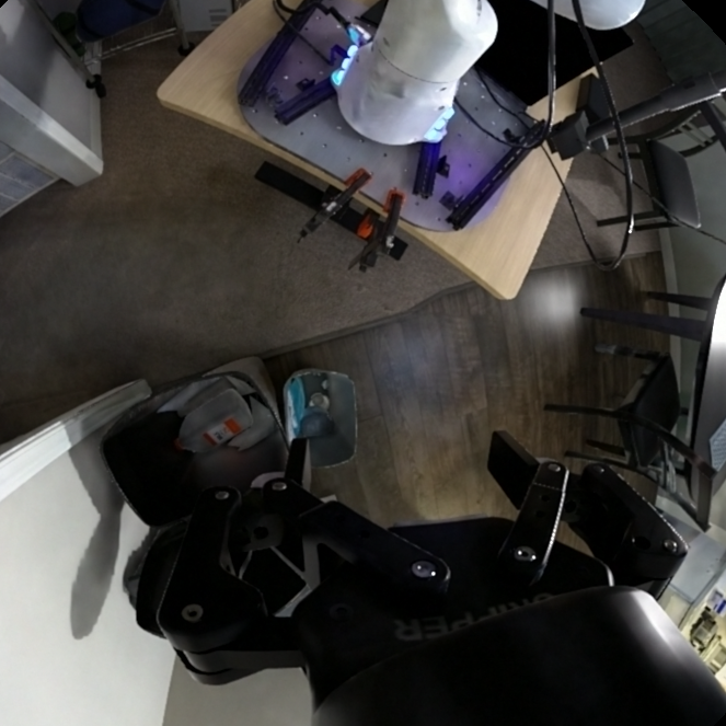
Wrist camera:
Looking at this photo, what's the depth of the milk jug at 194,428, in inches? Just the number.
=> 35.0
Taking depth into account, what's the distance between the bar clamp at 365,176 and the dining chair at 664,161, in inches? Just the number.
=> 63.4
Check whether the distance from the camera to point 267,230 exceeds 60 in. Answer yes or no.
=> no
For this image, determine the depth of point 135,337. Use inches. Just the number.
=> 41.9
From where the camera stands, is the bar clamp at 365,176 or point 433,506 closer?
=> bar clamp at 365,176
